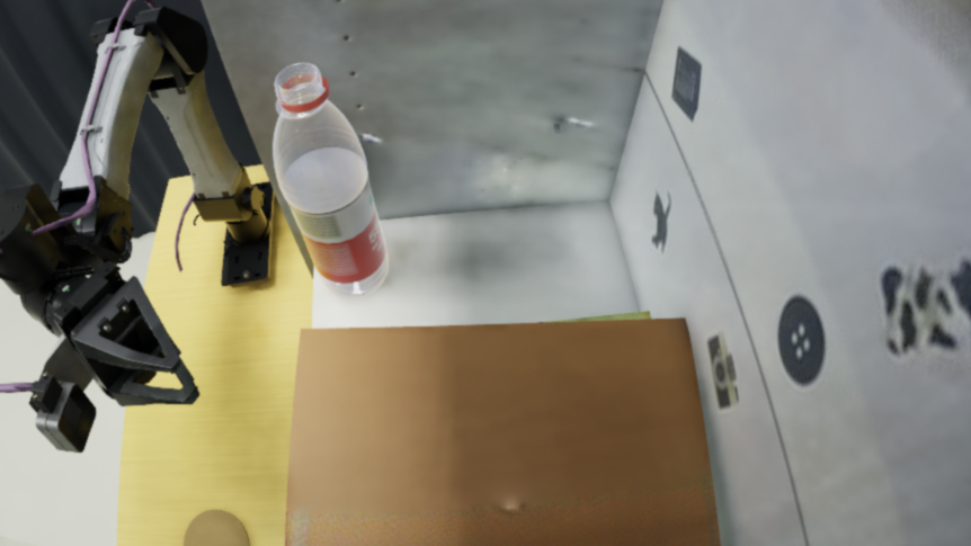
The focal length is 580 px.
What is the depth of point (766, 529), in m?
0.290
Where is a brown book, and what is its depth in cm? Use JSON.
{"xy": [516, 495], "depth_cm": 33.3}
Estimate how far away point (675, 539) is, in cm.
32.4
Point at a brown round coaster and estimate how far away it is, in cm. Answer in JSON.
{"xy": [226, 543], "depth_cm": 67.0}
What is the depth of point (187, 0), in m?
1.071
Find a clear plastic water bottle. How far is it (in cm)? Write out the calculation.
Position in the image: (339, 235)
Endpoints: (282, 195), (367, 167)
Apparent size = sqrt((367 - 282)**2 + (195 - 167)**2) = 89 px
Actual size ~ 6.0 cm
Depth = focal length * actual size / apparent size = 580 * 6.0 / 89 = 39.1 cm
